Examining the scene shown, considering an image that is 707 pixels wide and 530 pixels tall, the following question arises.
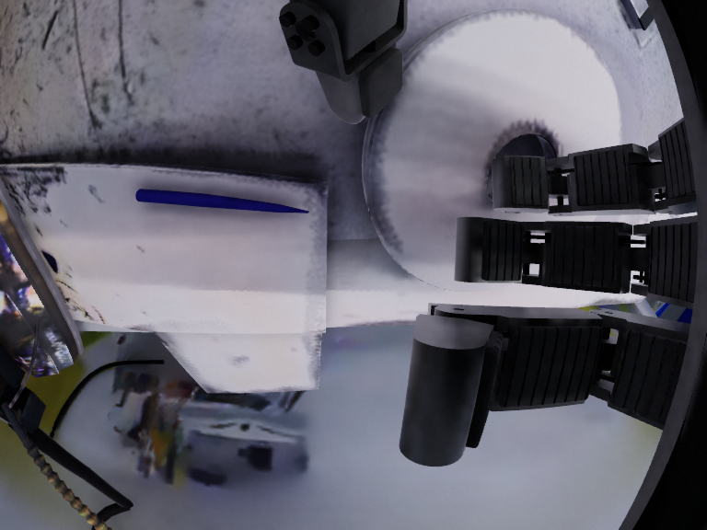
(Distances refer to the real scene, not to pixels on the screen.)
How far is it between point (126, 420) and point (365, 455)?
41.6 cm

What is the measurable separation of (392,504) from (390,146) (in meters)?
0.48

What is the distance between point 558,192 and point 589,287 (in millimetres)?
46

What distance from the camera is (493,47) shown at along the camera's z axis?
84 millimetres

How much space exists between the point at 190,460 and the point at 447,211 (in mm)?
500

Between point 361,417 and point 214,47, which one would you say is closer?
point 214,47

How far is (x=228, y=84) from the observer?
0.11 meters

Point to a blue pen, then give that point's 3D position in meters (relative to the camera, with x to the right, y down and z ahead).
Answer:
(144,196), at (-0.097, -0.032, 0.116)

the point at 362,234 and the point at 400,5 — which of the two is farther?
the point at 362,234

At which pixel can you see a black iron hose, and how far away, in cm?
(80, 470), 17.9 cm

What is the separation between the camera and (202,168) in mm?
122

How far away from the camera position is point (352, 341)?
2.018 feet

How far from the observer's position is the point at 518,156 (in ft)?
0.35

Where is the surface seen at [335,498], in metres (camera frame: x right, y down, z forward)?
(-0.026, 0.344, 0.359)

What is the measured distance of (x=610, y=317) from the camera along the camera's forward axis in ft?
0.21

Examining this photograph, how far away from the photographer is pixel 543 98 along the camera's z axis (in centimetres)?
9.7

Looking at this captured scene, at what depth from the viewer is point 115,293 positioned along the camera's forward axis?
6.36 inches

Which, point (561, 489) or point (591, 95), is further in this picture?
point (561, 489)

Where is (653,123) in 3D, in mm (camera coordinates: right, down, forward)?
(205, -97, 120)
